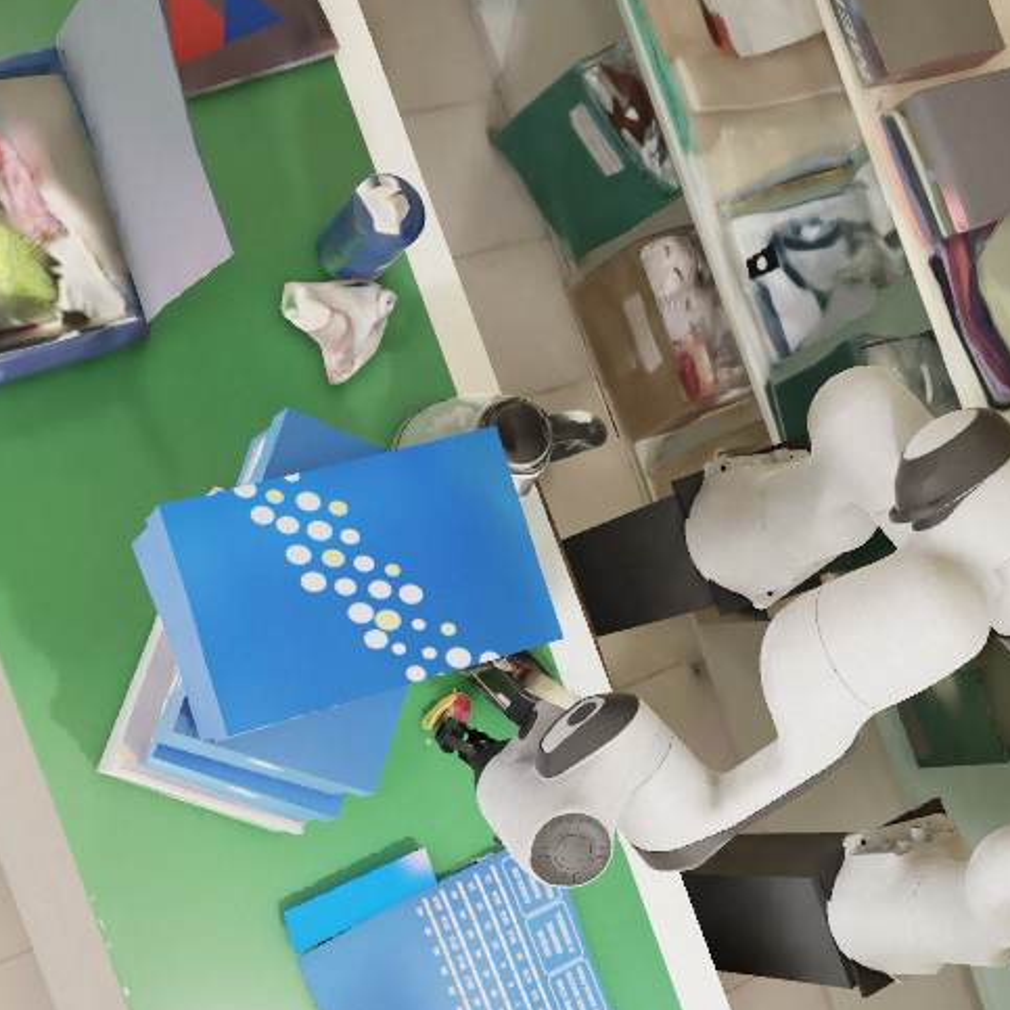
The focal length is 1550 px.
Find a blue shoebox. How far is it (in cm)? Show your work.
Pixel: (256, 651)
Endpoints: (165, 630), (526, 523)
Apparent size = √((526 - 165)² + (630 - 523)²) = 377 px
True size ≈ 31.2 cm
Distance = focal length · true size / apparent size = 1550 · 31.2 / 377 = 128.3 cm
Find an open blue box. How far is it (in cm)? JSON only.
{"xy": [103, 30], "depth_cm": 152.7}
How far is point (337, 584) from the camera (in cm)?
125.3
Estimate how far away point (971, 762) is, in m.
2.483
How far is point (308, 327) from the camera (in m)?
1.749
